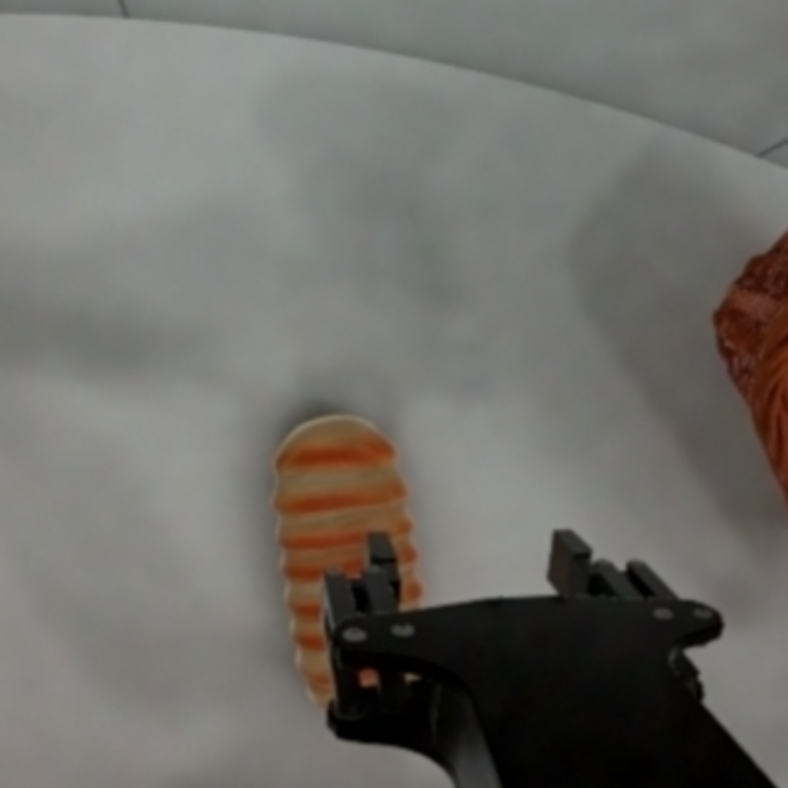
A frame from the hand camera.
Query: Looking at the image, how far left or right of the fingertips is the spot at (748,474) (meters)?
Result: Right 0.211 metres
Query: Which way must you shift to be aligned with the spot at (238,15): left or right?
Result: Left
Query: whats the distance gripper tips -> the spot at (298,274)
Give it in meters.
Result: 0.182 metres
Query: Would the hand remain short of the spot at (238,15) following a 0.07 metres forward move along its axis? Reply YES or NO.
Result: YES
Query: How far ahead along the tool axis is the spot at (748,474) from the TCP (meters)?
Result: 0.144 metres
